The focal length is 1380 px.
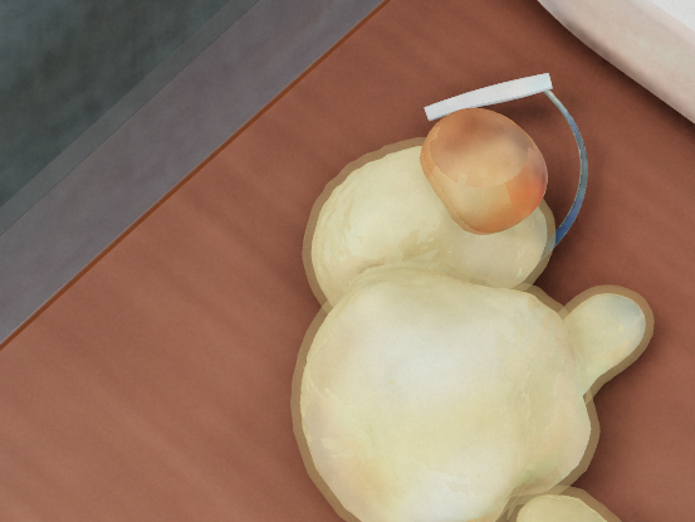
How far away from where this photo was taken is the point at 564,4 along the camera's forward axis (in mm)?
216

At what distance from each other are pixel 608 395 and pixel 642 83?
5.0cm

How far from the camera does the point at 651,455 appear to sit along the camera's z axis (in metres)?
0.199

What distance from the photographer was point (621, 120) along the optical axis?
22.2 centimetres

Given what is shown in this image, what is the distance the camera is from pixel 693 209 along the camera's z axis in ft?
0.708

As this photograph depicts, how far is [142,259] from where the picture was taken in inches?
8.37

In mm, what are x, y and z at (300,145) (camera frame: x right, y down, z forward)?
(-7, -18, 221)

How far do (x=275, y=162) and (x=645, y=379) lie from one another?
67mm

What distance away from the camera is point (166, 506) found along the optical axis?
0.645ft

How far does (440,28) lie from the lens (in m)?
0.230

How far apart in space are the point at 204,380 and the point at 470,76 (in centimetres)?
6.7

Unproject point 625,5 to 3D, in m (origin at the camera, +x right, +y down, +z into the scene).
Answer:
(0.041, -0.038, 0.205)

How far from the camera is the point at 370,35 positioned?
0.229 meters

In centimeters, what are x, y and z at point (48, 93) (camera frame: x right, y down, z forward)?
(-5.4, -3.0, 25.1)

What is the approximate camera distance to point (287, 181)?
0.218 metres
